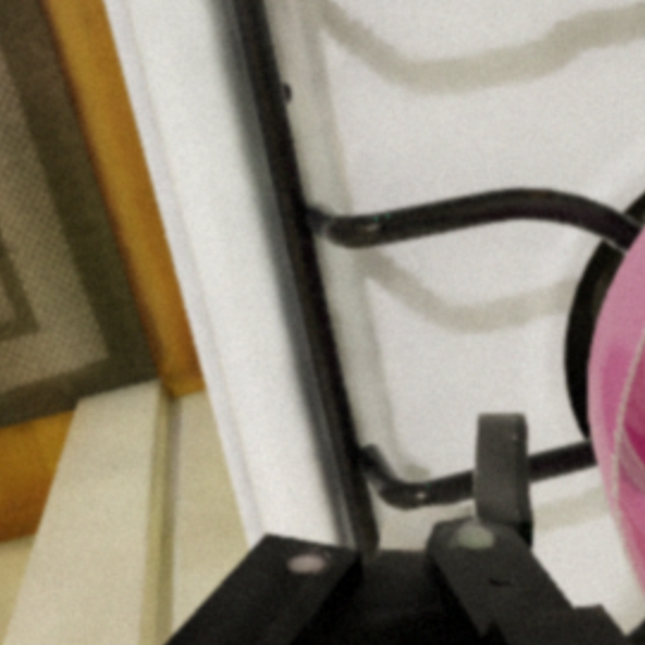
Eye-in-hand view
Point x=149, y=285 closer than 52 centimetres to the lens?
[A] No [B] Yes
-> A
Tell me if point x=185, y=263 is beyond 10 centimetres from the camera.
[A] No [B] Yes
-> B
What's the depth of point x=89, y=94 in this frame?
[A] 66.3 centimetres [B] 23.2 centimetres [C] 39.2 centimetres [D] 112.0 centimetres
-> D
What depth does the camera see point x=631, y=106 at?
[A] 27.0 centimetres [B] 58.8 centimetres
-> A
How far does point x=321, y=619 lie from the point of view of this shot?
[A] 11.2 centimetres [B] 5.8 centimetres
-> A
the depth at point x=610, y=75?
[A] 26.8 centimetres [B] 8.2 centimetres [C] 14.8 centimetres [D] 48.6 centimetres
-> A
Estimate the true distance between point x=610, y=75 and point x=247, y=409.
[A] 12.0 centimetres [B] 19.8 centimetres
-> A
